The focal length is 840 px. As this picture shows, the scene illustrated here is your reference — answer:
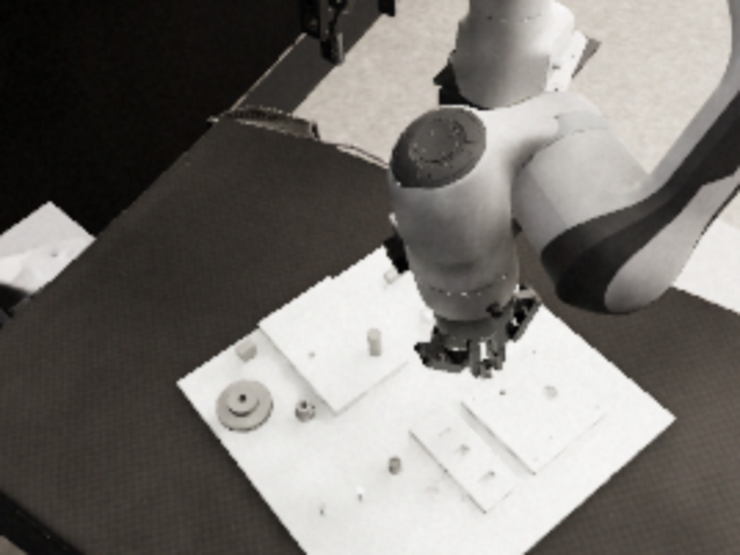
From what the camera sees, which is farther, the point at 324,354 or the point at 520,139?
the point at 324,354

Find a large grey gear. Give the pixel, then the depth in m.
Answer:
(236,412), 0.899 m

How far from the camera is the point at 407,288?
1009 mm

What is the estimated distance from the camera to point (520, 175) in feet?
2.005

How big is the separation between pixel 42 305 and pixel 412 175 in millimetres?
638

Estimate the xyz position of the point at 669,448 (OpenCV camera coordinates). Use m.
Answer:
(0.308, 0.176, 0.874)

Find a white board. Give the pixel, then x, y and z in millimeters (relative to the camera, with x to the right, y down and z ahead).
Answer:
[338, 498], at (-33, 224, 855)

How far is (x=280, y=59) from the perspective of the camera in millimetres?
2558

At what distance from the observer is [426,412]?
2.976 ft

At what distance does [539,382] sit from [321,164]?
0.440 m

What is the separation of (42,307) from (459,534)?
575 millimetres

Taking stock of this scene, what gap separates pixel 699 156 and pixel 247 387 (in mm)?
554

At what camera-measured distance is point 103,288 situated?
1.046 metres

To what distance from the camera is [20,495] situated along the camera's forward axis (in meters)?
0.880

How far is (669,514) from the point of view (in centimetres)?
83.2

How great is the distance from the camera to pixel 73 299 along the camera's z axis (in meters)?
1.038

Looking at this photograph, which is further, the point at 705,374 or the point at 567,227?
the point at 705,374

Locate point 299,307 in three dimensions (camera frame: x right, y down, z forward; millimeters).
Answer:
(-83, 35, 985)
